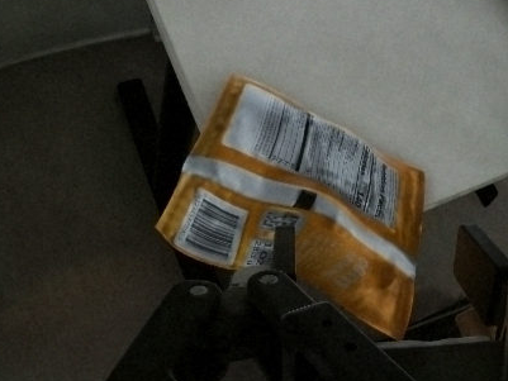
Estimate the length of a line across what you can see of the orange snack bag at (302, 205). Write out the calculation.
Real size ~ 14.6 cm
Opposite edges: (190, 153), (416, 259)
Apparent size = sqrt((416 - 190)**2 + (259 - 153)**2) = 250 px
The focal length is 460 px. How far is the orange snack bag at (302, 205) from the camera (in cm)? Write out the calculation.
Distance from the camera = focal length * real size / apparent size = 460 * 14.6 / 250 = 26.9 cm
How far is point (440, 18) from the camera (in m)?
0.427
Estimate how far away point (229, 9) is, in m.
0.339
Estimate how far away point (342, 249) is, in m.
0.234
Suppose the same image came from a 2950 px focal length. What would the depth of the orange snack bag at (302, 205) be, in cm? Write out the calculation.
Distance from the camera = focal length * real size / apparent size = 2950 * 14.6 / 250 = 172.3 cm
